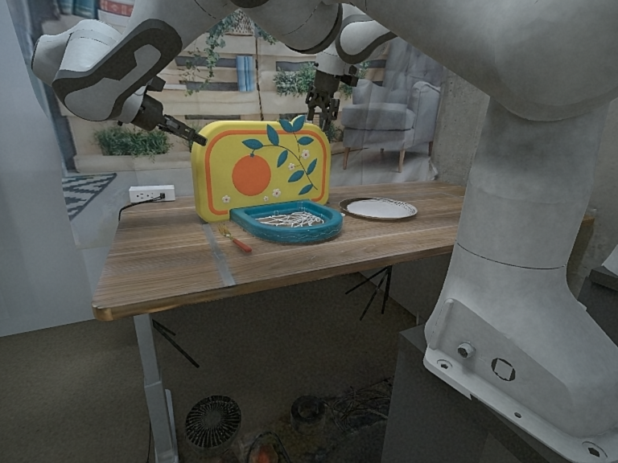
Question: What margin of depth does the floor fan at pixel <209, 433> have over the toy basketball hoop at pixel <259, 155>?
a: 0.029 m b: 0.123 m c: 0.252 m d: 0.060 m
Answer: c

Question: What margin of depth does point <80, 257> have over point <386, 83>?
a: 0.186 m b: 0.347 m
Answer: b

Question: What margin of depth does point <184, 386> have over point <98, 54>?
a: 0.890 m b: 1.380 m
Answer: a

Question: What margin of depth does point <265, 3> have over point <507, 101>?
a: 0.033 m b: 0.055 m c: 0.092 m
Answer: c

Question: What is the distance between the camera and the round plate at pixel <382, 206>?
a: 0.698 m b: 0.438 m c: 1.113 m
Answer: c

